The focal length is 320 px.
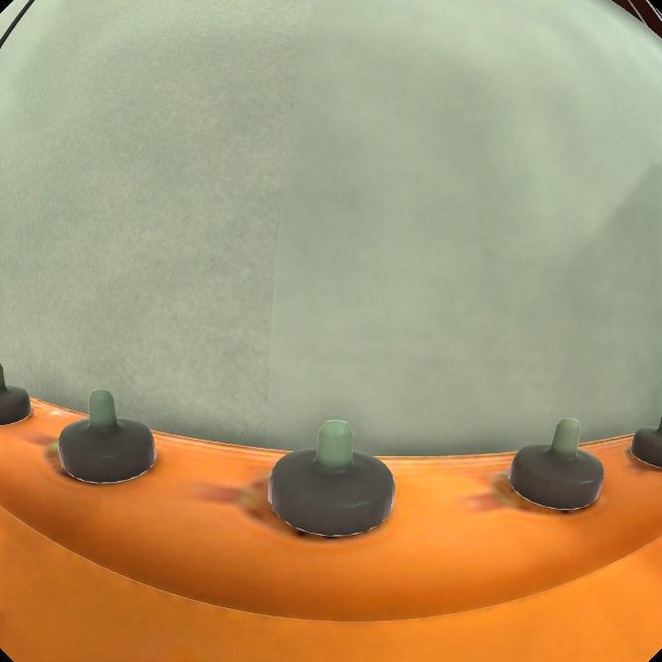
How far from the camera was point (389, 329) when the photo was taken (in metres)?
0.12

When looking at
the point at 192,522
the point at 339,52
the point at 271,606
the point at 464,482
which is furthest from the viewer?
the point at 339,52

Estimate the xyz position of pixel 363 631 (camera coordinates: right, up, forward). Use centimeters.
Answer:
(0.5, -4.7, 3.3)

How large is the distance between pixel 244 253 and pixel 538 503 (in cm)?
13.6

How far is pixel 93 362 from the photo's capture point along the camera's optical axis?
0.401 ft

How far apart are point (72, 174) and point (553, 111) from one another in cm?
26.7

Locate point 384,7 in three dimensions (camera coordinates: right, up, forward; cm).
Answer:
(3.1, 18.5, 11.1)

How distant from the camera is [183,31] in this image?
11.3 cm

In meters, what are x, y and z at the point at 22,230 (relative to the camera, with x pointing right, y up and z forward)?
(-0.188, 0.062, 0.120)

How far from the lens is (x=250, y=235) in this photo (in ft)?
0.39

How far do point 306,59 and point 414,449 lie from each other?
18.7 centimetres

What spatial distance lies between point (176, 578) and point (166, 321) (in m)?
0.10

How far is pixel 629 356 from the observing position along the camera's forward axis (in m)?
0.12

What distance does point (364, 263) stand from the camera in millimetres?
118

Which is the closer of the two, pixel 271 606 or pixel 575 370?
pixel 271 606

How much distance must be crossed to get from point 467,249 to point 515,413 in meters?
0.07

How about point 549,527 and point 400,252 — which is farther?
point 400,252

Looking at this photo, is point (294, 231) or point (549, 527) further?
point (294, 231)

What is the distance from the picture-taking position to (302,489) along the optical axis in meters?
0.07

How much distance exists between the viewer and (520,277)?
11.8 centimetres

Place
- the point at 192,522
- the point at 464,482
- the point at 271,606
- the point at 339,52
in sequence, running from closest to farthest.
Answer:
1. the point at 271,606
2. the point at 192,522
3. the point at 464,482
4. the point at 339,52

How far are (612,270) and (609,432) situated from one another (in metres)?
0.09

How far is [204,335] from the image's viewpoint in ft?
0.40
